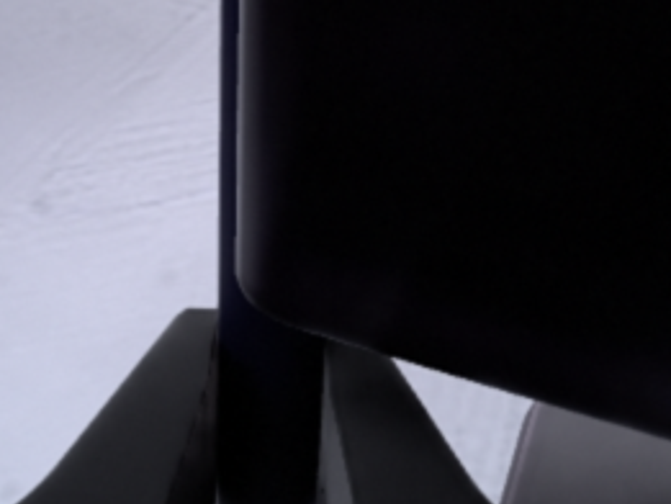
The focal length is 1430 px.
- Please report the distance between the lens and point (448, 106).
A. 0.069 m
B. 0.037 m
C. 0.128 m
- A
- Depth estimate for point (248, 325), please.
A. 0.103 m
B. 0.067 m
C. 0.028 m
D. 0.044 m
- A
- distance camera point (163, 93)
A. 0.362 m
B. 0.542 m
- B
- Can you tell me which is farther away, point (564, 479) or point (291, 235)?
A. point (564, 479)
B. point (291, 235)
- A
- Quick one: depth of point (376, 14)?
A. 0.253 m
B. 0.066 m
C. 0.129 m
D. 0.496 m
- B
- How far does the camera sit from point (489, 430)?
A. 0.096 m
B. 0.421 m
C. 0.201 m
D. 0.883 m
- B
- Using depth, how far is point (163, 93) from point (448, 106)?
A. 0.846 m
B. 1.487 m
C. 0.481 m
D. 0.274 m
- C
